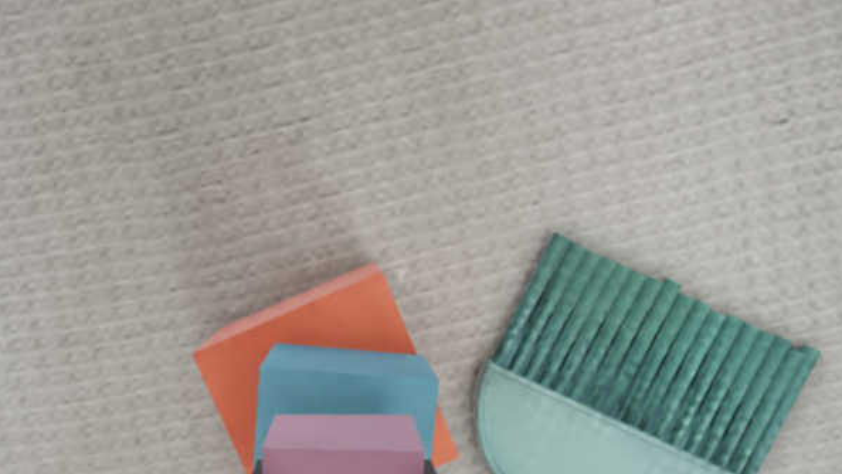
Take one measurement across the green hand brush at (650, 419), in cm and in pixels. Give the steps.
True span: about 12.1 cm
Edge pixels: (499, 346), (758, 471)
Span in pixels = sqrt((758 - 499)^2 + (471 - 346)^2) = 288 px
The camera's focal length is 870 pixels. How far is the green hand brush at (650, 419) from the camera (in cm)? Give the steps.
Distance = focal length * true span / span in pixels = 870 * 12.1 / 288 = 36.6 cm
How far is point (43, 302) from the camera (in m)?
0.361
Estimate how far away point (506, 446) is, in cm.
36.1
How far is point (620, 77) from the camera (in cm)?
34.7
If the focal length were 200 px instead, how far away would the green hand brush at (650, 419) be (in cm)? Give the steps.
Distance = focal length * true span / span in pixels = 200 * 12.1 / 288 = 8.4 cm
